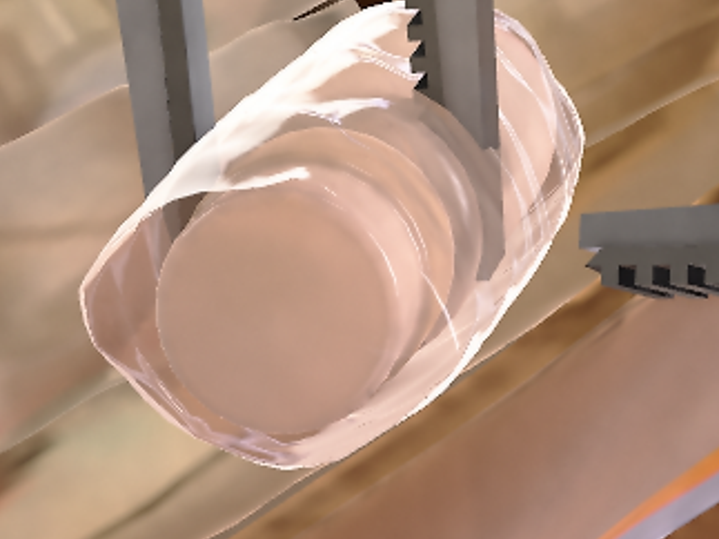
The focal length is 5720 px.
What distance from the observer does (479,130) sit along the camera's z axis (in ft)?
2.300

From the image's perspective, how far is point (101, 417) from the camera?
0.943m

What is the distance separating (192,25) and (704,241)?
146mm

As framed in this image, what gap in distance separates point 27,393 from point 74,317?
0.048 feet

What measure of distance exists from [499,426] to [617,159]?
123mm

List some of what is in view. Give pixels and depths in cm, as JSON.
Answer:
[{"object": "pale pinkish cylinder", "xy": [363, 243], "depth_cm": 64.4}]

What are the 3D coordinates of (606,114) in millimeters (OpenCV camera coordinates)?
(41, -25, 940)

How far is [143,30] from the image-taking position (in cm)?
70.5

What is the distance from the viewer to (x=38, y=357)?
92.0 centimetres

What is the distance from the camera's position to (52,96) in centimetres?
95.9

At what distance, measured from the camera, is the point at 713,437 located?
99.4 centimetres

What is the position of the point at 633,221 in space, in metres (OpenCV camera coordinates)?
(0.028, -0.005, 0.582)

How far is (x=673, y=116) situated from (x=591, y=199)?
0.020 meters

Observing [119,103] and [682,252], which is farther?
[119,103]

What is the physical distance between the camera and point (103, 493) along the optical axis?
3.083 feet

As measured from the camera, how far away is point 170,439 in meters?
0.940
